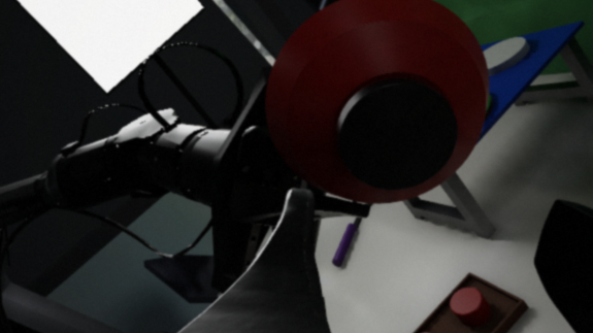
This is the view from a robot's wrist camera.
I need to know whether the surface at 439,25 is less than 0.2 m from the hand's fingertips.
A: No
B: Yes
B
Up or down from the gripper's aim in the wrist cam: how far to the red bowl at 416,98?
Up: 0.018 m
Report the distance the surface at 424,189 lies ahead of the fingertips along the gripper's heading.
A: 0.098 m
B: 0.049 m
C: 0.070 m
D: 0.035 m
C
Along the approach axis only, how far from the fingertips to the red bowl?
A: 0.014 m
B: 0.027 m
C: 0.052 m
C
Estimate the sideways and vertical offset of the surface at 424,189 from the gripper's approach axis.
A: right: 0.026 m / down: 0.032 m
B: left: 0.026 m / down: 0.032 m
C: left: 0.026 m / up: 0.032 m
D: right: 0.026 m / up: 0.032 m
A
